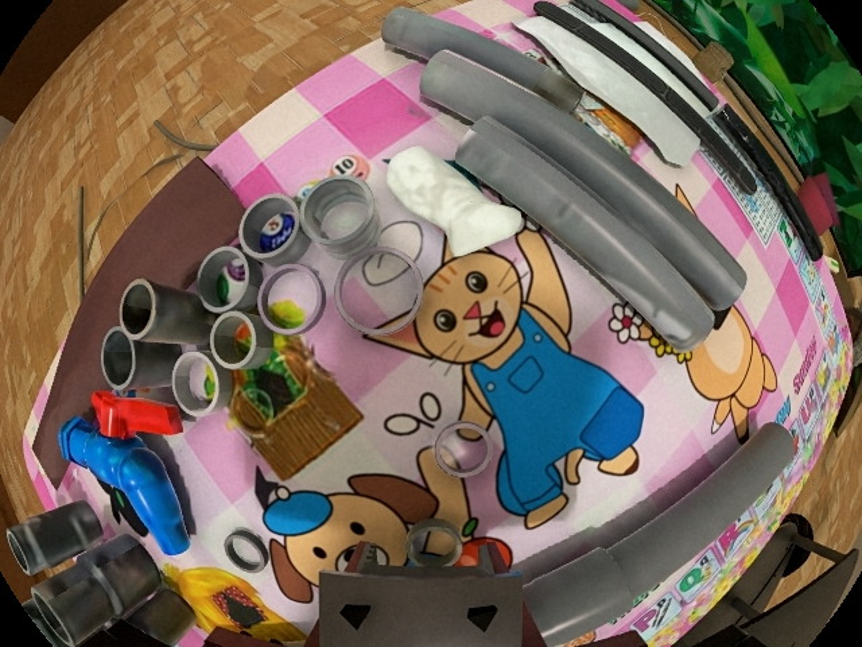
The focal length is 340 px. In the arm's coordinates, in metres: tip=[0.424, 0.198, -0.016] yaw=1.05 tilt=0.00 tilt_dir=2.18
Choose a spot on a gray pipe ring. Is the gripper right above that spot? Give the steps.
Gray pipe ring: at (434, 522)
Where the gripper would land: (427, 539)
Offset right in the image ~ 0.002 m
Offset up in the image ~ 0.012 m
Image right, in the arm's axes = (cos(yaw), sin(yaw)) = (cos(1.05), sin(1.05)) = (0.498, 0.867)
Image up, in the arm's axes = (-sin(yaw), cos(yaw)) = (-0.867, 0.498)
Move = offset right * image right + offset up * image up = 0.002 * (0.498, 0.867) + 0.012 * (-0.867, 0.498) = (-0.009, 0.008) m
New position = tip + move = (0.424, 0.198) + (-0.009, 0.008) = (0.415, 0.206) m
Length of the move = sqrt((-0.009)**2 + 0.008**2) = 0.012 m
Lined up (within 0.02 m)? 0.012 < 0.02, so yes
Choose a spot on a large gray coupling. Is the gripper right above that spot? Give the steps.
Large gray coupling: at (140, 569)
Where the gripper would land: (427, 539)
Offset right in the image ~ -0.174 m
Offset up in the image ~ -0.053 m
Image right, in the arm's axes = (cos(yaw), sin(yaw)) = (cos(1.05), sin(1.05)) = (0.498, 0.867)
Image up, in the arm's axes = (-sin(yaw), cos(yaw)) = (-0.867, 0.498)
Move = offset right * image right + offset up * image up = -0.174 * (0.498, 0.867) + (-0.053) * (-0.867, 0.498) = (-0.041, -0.177) m
New position = tip + move = (0.424, 0.198) + (-0.041, -0.177) = (0.383, 0.021) m
Length of the move = sqrt((-0.041)**2 + (-0.177)**2) = 0.182 m
Lined up (within 0.02 m)? 0.182 >= 0.02, so no
